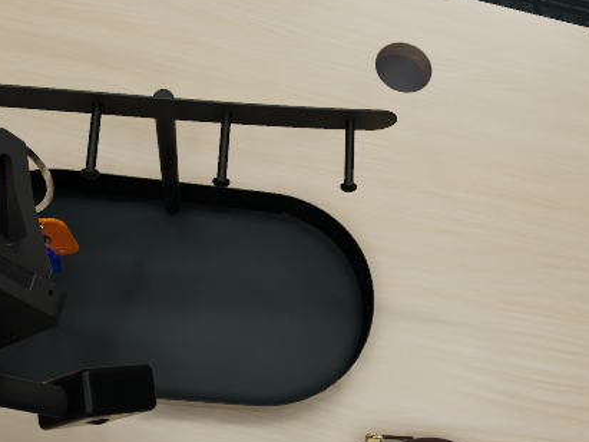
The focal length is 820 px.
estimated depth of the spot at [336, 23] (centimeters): 69.1
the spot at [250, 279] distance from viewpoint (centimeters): 59.3
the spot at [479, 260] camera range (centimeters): 62.6
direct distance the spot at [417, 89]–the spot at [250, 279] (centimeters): 23.2
